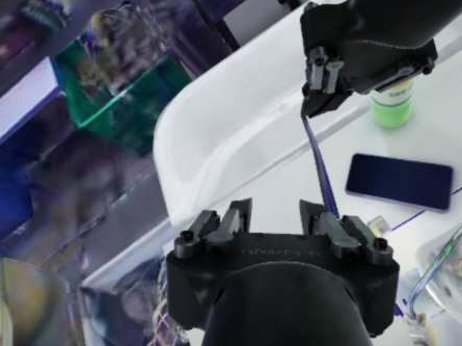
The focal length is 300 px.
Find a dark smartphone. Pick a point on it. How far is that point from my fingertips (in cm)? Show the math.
Where the fingertips would meet: pixel (275, 201), depth: about 23.5 cm
Dark smartphone: pixel (386, 186), depth: about 51.2 cm
Ahead = object depth - fingertip depth = 51.2 - 23.5 = 27.7 cm
Right of the fingertips: about 19.9 cm
Down from the fingertips: about 1.1 cm
Distance = sqrt(ahead^2 + right^2 + down^2) = sqrt(27.7^2 + 19.9^2 + 1.1^2) = 34.1 cm
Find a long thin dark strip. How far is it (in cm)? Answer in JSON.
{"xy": [330, 197], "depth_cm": 25.2}
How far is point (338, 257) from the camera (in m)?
0.12
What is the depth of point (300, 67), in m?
0.87
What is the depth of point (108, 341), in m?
0.92
